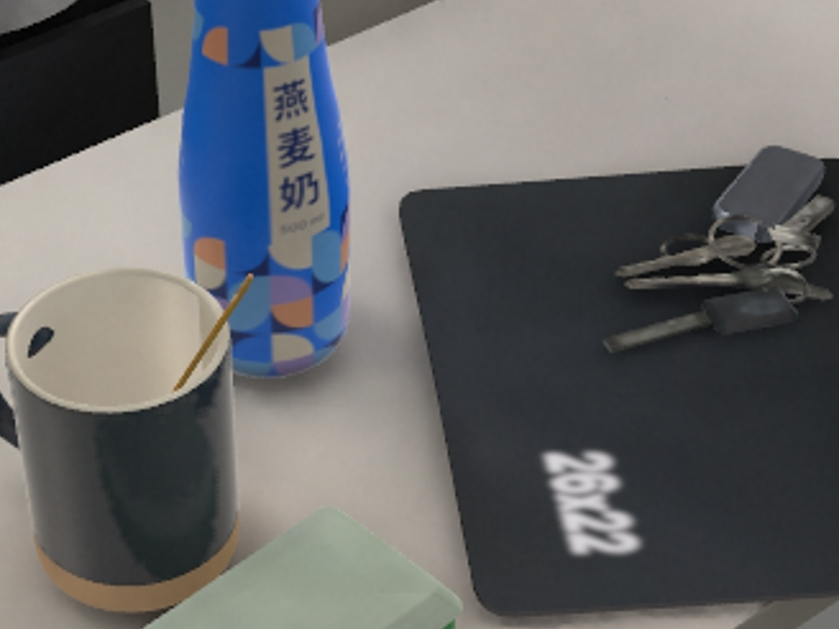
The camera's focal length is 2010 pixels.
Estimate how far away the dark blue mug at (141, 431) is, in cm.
72.4
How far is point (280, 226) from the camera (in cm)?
77.4
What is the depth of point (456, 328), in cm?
84.0
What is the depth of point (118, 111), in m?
1.10
